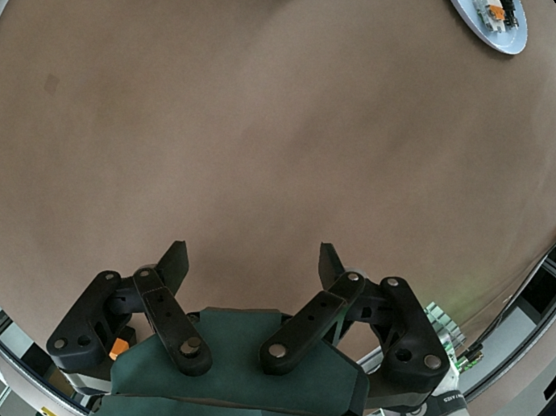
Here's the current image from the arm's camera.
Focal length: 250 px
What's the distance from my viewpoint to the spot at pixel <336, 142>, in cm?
24.5cm
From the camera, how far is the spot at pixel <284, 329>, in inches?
2.8in
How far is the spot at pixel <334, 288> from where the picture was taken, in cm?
9.8cm
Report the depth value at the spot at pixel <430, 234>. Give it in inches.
11.2in
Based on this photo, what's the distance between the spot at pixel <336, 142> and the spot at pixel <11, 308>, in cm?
84.3cm
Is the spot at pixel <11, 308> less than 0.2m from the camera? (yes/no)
no
